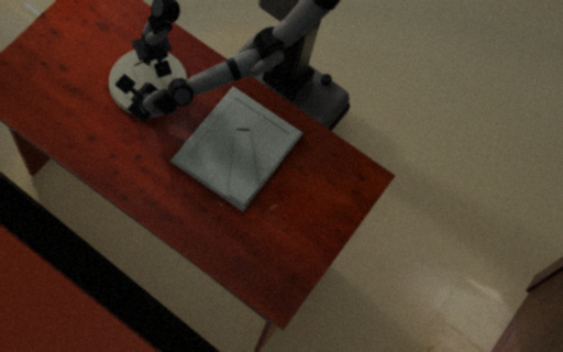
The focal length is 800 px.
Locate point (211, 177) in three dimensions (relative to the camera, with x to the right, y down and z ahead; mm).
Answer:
(-204, 5, 2354)

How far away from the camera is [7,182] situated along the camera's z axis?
9.870 feet

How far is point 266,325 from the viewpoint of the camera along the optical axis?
2527 mm

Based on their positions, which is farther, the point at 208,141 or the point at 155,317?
the point at 155,317

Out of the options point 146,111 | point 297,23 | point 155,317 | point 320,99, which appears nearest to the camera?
point 297,23

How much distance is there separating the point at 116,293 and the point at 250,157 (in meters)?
0.856

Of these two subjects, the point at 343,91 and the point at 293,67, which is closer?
the point at 293,67

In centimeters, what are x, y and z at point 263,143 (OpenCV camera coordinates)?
(-5.5, -9.7, 241.8)

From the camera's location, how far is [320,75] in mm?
3188

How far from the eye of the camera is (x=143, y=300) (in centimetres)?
289.4

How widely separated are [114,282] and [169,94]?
972 millimetres

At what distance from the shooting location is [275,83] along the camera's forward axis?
3.091 metres

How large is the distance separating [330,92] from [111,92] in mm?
1016

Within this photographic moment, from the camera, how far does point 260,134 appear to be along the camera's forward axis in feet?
7.965

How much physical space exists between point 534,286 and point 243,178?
4.468 feet

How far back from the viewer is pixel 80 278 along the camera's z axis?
2.899 meters

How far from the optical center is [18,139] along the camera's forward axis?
9.217 feet
